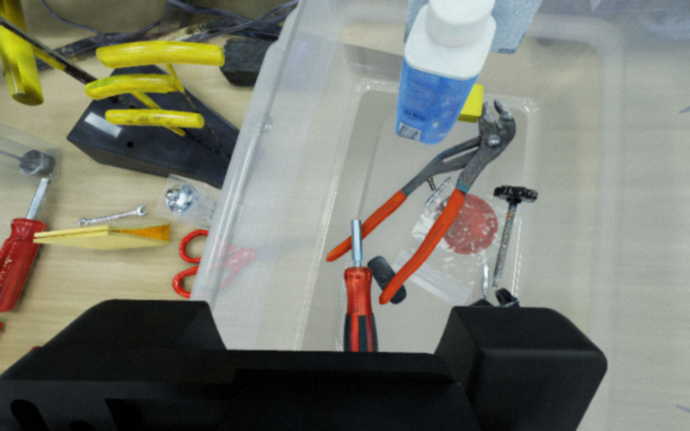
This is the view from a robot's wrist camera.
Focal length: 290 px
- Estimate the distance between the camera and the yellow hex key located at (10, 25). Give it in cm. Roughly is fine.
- Around 19 cm.
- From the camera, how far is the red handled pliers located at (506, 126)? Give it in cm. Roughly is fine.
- I'd say 29 cm.
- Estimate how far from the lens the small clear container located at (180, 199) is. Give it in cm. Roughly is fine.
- Close to 25 cm.
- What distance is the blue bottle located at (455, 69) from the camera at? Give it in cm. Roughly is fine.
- The blue bottle located at (455, 69) sits about 20 cm away.
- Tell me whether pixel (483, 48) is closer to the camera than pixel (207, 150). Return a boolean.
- true
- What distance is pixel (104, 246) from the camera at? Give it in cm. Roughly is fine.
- 31 cm or so.
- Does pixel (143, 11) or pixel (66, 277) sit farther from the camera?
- The farther one is pixel (143, 11).
